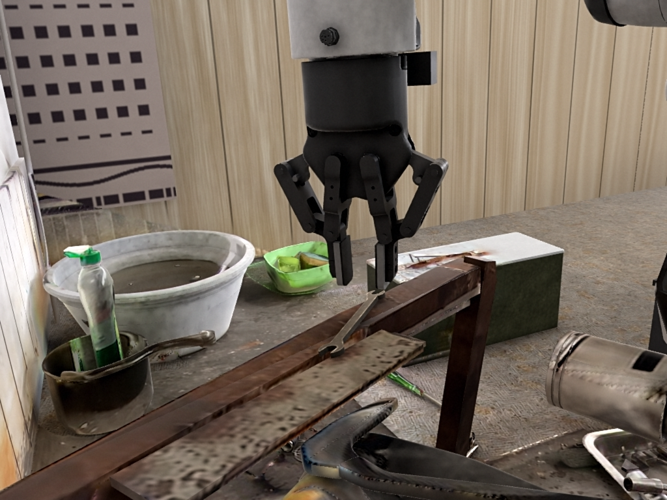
The green screwdriver near (402, 381) has a depth from the camera of 1081 millimetres.
The direct distance between the spot at pixel (314, 23) and the clear bottle near (94, 304) works out to 783 millimetres.
Straight-line distance, the green screwdriver near (402, 381) to the wrench near (339, 346): 715 millimetres.
The distance between the camera and the clear bottle near (94, 304) comes out to 996 millimetres.
The wrench near (339, 346) has a depth from the camera of 401 millimetres.
